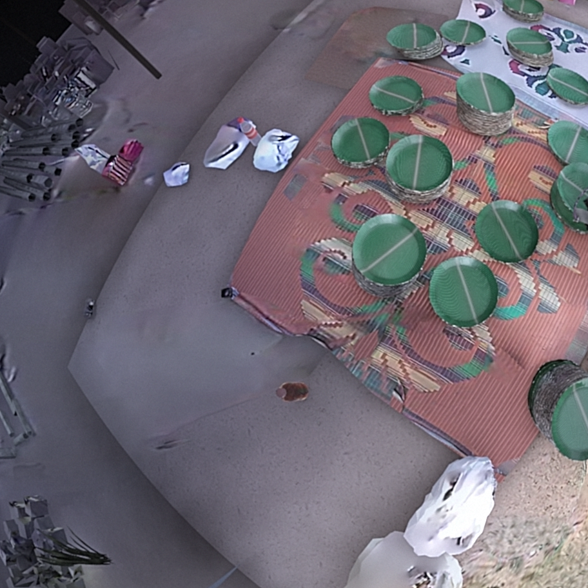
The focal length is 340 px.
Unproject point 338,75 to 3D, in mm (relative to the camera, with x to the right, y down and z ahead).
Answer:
(297, -1462, 1964)

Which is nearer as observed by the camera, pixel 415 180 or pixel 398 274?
pixel 398 274

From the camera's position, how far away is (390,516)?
1.268 meters

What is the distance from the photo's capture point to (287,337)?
5.457 feet

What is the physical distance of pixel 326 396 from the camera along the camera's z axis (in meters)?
1.521

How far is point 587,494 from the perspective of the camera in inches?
36.80

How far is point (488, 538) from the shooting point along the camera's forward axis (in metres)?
1.069

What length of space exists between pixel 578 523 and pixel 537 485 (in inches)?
13.35

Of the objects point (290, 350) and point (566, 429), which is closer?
point (566, 429)

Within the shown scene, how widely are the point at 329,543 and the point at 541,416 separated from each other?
1107 mm

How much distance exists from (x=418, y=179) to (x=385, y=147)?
0.849ft

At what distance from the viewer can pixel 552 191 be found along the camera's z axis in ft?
4.148

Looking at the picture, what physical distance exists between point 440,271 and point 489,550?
4.335ft

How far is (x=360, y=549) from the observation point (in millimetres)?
1267

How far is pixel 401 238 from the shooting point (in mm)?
1416

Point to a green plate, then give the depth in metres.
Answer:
(570,138), 1.274 metres

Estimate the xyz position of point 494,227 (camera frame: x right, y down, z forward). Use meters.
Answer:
(0.936, -0.312, 1.393)

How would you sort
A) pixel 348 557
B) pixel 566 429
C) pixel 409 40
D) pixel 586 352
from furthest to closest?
pixel 409 40 > pixel 348 557 > pixel 586 352 > pixel 566 429
